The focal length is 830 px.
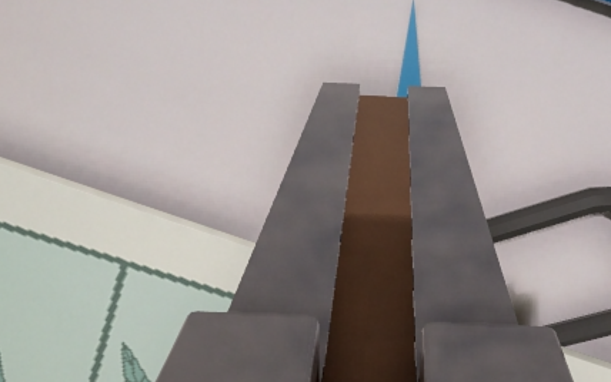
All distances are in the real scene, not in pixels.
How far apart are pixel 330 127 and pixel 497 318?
1.19 inches

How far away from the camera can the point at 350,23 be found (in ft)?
0.32

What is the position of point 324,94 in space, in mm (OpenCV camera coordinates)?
(2, -9, 80)

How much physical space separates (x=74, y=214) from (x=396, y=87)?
4.2 cm

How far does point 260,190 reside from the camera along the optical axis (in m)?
0.11

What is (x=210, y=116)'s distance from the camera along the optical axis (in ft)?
0.34

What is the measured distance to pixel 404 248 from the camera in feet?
0.18

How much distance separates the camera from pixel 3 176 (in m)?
0.10

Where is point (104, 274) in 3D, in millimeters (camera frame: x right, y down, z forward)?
(-25, 11, 107)

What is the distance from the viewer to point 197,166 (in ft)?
0.35

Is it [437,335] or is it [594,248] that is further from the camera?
[594,248]

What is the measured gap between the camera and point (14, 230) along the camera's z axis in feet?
0.35

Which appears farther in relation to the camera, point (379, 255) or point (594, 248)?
point (594, 248)

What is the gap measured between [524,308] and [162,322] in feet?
0.16

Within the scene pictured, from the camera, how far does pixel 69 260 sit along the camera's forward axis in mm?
107

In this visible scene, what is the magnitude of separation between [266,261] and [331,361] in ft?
0.03

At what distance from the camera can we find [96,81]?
103 millimetres

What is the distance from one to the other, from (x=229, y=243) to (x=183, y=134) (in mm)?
15

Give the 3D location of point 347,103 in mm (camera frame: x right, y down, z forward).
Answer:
(4, -8, 78)
